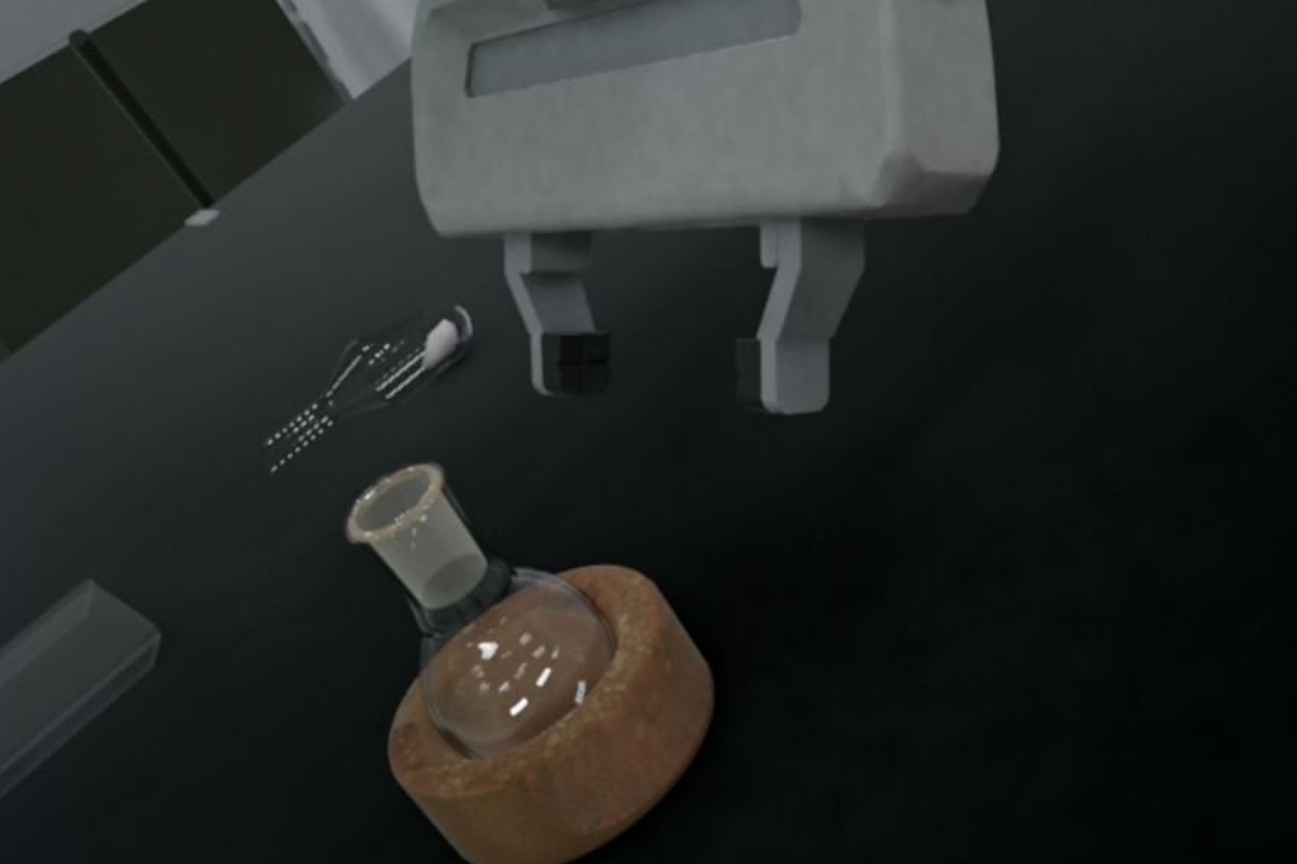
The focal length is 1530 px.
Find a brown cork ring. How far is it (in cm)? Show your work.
Pixel: (617, 723)
Edge pixels: (431, 820), (685, 633)
Size in pixels = √((685 − 431)² + (820 − 633)²) = 315 px
Actual size ≈ 7.5 cm
Distance = focal length × actual size ÷ size in pixels = 1530 × 7.5 ÷ 315 = 36.4 cm
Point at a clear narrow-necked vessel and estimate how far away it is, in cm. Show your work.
Pixel: (412, 342)
Edge pixels: (343, 350), (376, 411)
Size in pixels = √((376 − 343)² + (411 − 350)²) = 69 px
Actual size ≈ 3.0 cm
Distance = focal length × actual size ÷ size in pixels = 1530 × 3.0 ÷ 69 = 66.5 cm
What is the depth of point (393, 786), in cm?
42.8
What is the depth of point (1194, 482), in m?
0.370
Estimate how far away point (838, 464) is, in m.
0.454
